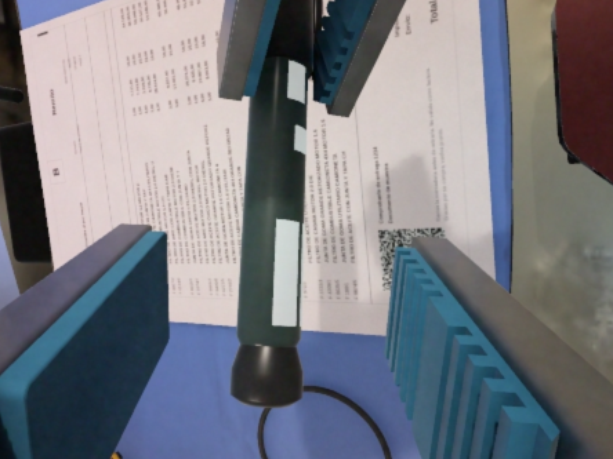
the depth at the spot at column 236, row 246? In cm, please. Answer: Roughly 26.8 centimetres.
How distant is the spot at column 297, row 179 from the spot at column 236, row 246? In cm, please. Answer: Looks like 15.4 centimetres.
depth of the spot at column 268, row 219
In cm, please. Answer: It's 11.5 centimetres away.
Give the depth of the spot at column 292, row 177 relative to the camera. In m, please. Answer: The depth is 0.119 metres.
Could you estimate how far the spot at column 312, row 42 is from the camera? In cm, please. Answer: 13.1 centimetres.
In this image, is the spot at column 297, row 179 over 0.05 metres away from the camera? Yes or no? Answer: Yes
